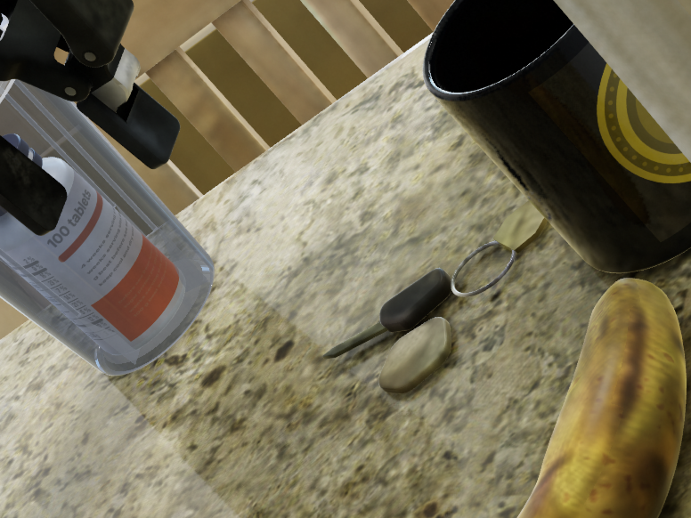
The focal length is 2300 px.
At what distance from the camera does the banana at column 640, row 383 appear? Use m. Format: JSON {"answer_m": 0.734}
At what distance from the camera does the spot at column 363, row 203 appear? Use m. Format: JSON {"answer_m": 0.995}
At what distance from the camera does the spot at column 181, row 4 appear? Use m. Format: JSON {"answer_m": 1.205}
At what distance from the camera does the spot at column 274, row 459 appear? Use m. Format: JSON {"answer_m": 0.905}
